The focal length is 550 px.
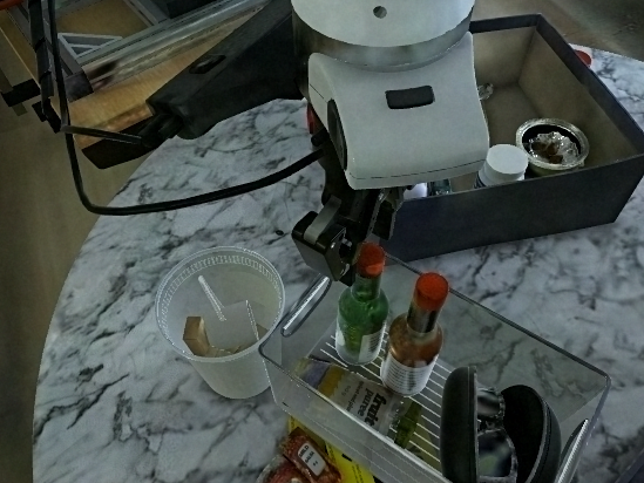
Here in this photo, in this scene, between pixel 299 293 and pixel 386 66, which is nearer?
pixel 386 66

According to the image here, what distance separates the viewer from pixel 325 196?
0.345 meters

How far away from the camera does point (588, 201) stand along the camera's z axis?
636mm

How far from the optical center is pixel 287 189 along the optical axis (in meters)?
0.736

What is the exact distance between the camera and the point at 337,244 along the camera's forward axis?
34.6 centimetres

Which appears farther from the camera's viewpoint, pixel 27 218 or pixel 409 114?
pixel 27 218

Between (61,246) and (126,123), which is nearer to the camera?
(126,123)

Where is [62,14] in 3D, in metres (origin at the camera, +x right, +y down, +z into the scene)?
(-0.429, -0.376, 0.898)

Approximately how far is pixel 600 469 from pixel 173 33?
76.3 centimetres

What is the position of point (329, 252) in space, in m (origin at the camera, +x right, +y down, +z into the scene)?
(0.004, 0.007, 0.340)

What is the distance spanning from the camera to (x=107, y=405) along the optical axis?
0.568 m

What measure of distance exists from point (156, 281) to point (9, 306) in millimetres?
1085

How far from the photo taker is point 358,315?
0.498m

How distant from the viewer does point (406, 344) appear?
479 millimetres

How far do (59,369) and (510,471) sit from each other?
0.472m

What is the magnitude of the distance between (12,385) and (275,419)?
1.113m

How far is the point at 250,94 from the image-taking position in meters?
0.305
